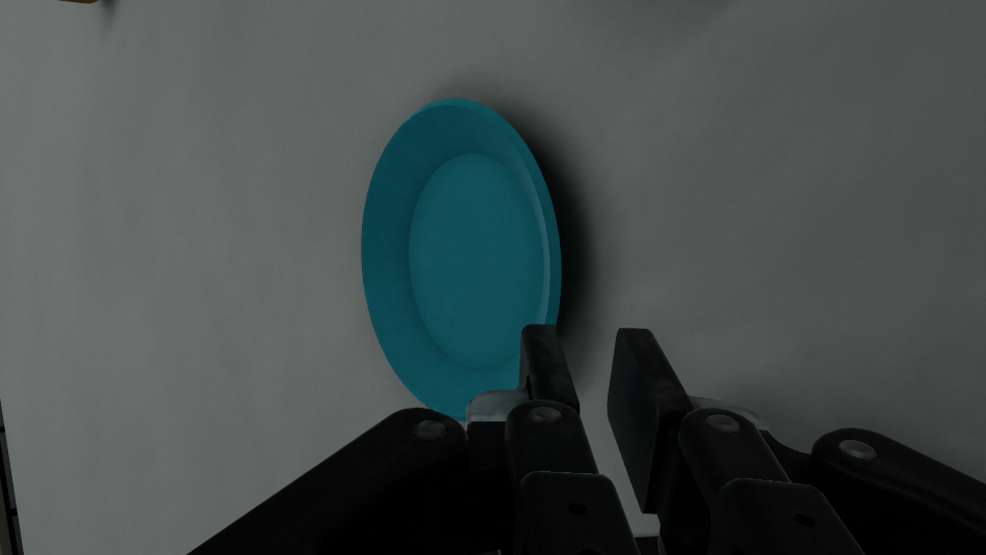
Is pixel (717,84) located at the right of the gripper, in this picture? yes
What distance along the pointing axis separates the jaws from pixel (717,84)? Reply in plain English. Pixel (717,84) lies ahead of the gripper tips, along the gripper axis, by 29 mm.
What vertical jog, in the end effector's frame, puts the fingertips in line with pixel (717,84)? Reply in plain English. From the hand camera's perspective, pixel (717,84) is offset from the gripper centerline by 55 mm up.
